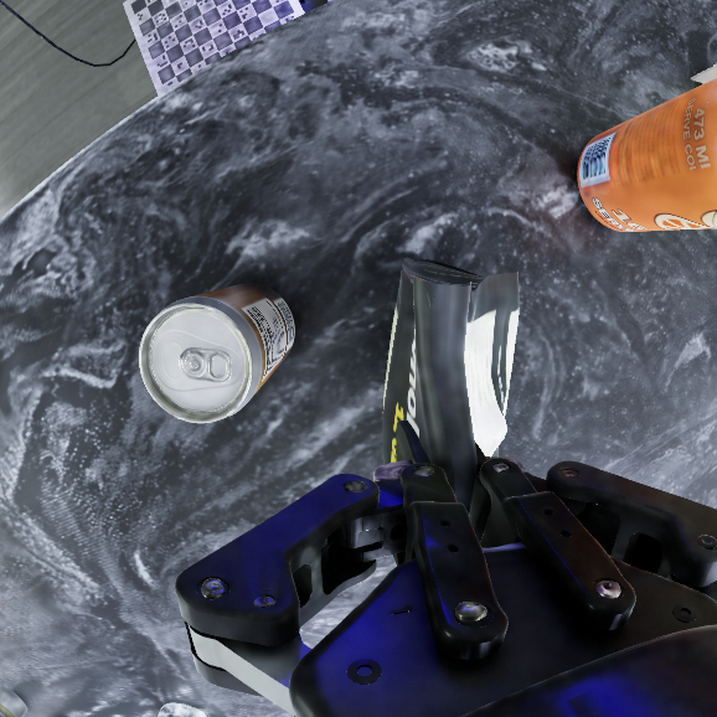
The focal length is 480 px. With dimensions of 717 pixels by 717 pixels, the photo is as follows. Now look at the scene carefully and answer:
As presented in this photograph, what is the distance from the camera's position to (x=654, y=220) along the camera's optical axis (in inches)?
8.12

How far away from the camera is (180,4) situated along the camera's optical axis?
44.1cm

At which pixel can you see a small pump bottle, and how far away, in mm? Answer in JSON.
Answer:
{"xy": [9, 711], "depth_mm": 401}

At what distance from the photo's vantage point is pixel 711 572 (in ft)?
0.250

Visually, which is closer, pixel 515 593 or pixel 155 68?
pixel 515 593

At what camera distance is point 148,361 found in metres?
0.205

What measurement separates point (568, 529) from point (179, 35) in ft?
2.017

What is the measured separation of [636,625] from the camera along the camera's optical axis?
2.62 inches

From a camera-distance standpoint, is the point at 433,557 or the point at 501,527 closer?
the point at 433,557

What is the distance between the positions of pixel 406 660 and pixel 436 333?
0.083m

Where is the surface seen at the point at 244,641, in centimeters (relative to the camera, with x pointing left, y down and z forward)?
(2.0, 5.3, 7.6)

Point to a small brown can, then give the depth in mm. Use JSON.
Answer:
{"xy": [240, 325], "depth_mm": 199}

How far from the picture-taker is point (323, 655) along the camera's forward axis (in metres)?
0.067

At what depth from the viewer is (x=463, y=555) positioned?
0.084 metres

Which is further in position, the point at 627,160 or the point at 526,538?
the point at 627,160

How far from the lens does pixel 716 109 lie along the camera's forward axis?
0.126 m

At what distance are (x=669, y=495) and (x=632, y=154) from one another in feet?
0.558

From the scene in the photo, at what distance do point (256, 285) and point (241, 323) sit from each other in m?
0.081

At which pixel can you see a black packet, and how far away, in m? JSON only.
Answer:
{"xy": [438, 321], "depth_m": 0.126}

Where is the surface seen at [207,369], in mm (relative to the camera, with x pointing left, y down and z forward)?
(66, 5, 201)
